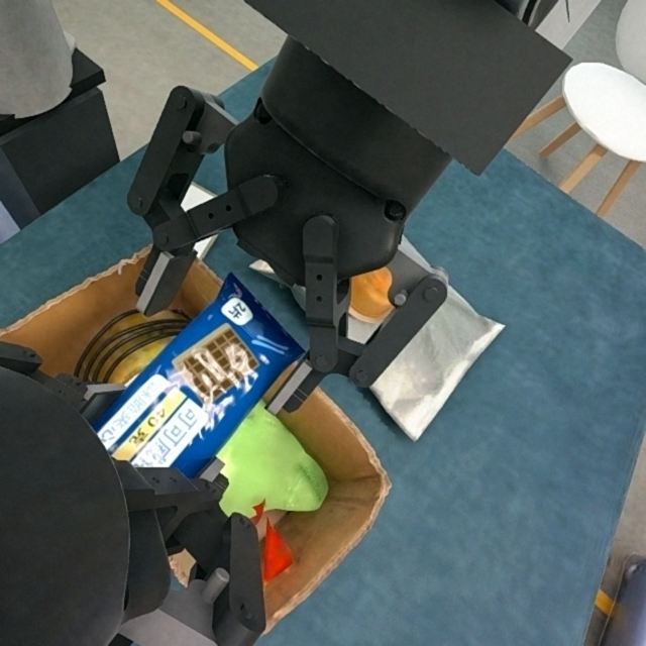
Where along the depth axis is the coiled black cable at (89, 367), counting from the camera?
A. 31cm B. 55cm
A

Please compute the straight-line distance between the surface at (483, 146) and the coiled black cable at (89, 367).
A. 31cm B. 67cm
A

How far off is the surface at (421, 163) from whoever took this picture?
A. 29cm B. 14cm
B

